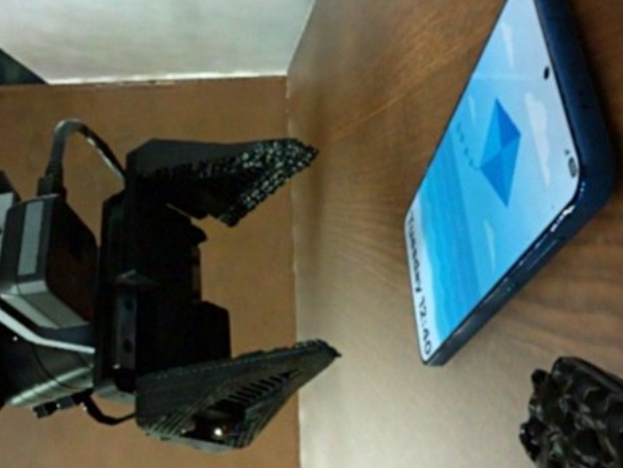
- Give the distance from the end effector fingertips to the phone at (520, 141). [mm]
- approximately 129 mm
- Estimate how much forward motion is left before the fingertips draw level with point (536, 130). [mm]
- approximately 92 mm
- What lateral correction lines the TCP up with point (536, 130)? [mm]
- 82 mm right
